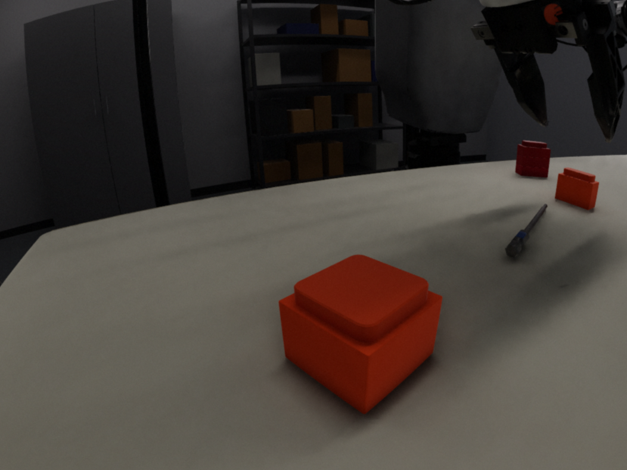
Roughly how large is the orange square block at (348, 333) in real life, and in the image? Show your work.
Actual size ≈ 3.8 cm
Edges: (308, 374), (409, 272)
Apparent size = sqrt((409 - 308)^2 + (374 - 272)^2) = 144 px
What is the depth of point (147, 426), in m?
0.076
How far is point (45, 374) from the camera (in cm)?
8.9
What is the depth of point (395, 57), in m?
0.434
